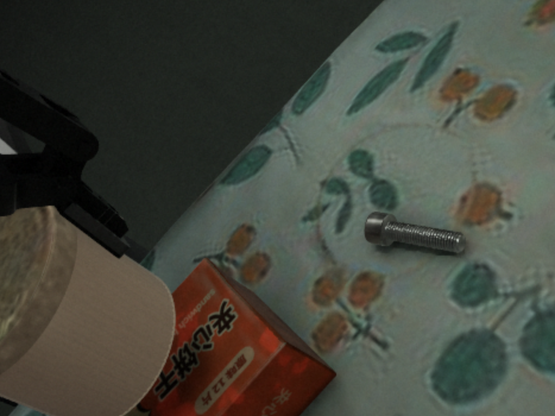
the round container at (x=76, y=367) vs the small silver bolt at (x=383, y=231) nearer: round container
front-most of the surface at (x=303, y=137), the surface at (x=410, y=366): surface at (x=410, y=366)
sensor-to-surface at (x=319, y=86) distance (mm): 497
the surface at (x=319, y=86)–the small silver bolt at (x=383, y=231) distance (mm): 145
